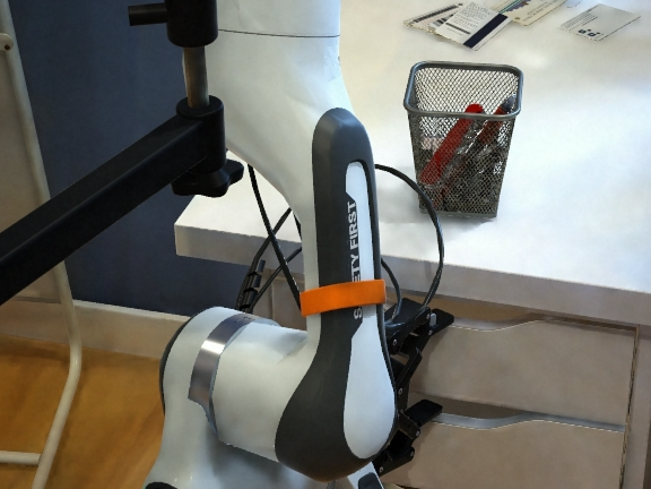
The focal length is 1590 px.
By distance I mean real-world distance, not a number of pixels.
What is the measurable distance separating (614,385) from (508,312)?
177 millimetres

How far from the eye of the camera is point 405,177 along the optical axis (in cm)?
128.9

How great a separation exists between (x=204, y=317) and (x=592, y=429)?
0.405 meters

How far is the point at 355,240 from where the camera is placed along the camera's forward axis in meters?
1.092

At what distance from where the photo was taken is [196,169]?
2.612 feet

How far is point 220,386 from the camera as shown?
44.61 inches

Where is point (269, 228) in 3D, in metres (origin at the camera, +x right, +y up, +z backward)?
(-0.040, 0.012, -1.142)

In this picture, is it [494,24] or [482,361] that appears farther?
[494,24]

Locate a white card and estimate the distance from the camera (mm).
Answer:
[470,27], 1719 mm

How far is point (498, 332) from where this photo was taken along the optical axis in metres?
1.374

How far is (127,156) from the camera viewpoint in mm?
752

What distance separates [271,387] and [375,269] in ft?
0.359

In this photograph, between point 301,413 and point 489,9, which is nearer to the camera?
point 301,413

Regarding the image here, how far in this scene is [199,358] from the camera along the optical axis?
1147 millimetres

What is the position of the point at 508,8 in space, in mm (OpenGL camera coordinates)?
(203, 262, -1765)

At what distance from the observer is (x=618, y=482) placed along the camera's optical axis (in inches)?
55.65

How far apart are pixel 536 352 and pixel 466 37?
456 mm

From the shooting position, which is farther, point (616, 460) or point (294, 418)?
point (616, 460)
